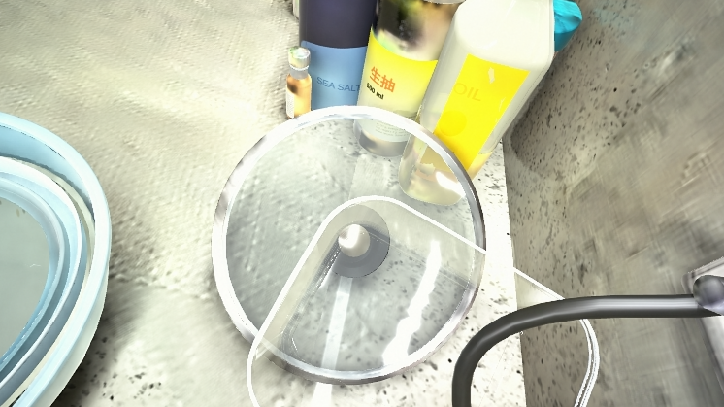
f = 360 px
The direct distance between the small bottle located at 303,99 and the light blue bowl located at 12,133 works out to 21 centimeters.
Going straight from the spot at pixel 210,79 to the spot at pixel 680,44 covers 39 centimeters.
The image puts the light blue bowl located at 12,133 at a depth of 21 centimeters.
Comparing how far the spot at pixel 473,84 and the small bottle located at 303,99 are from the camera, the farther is the small bottle located at 303,99.
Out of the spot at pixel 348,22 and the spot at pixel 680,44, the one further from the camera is the spot at pixel 348,22.
